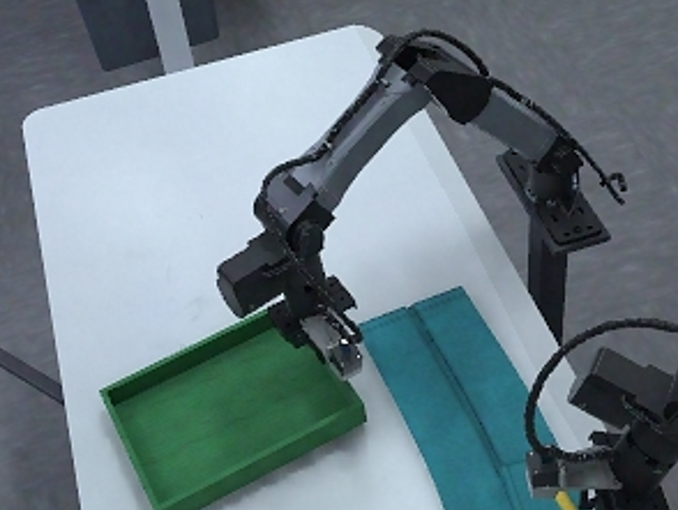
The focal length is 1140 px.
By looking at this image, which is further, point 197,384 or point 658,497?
point 197,384

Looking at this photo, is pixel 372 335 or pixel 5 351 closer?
pixel 372 335

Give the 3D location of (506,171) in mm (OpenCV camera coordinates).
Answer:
(250, -125, 1715)

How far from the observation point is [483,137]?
291.5 cm

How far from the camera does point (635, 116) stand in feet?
9.554

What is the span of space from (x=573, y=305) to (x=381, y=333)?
1084mm

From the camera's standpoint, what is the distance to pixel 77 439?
149.1 centimetres

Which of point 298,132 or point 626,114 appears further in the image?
point 626,114

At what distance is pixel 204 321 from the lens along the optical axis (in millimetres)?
1602

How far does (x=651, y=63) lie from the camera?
3042mm

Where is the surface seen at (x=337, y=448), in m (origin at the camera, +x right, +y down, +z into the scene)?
(-0.002, 0.242, 1.446)

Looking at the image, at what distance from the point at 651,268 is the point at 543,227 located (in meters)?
1.031

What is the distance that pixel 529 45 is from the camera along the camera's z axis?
10.314ft

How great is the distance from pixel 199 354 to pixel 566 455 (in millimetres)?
547

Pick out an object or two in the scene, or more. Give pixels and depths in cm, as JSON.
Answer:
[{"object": "box", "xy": [204, 391], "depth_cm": 151.3}]

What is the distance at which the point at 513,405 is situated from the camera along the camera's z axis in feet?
4.770

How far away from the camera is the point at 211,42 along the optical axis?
3.294 meters

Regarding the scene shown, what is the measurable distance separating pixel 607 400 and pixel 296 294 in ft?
1.344
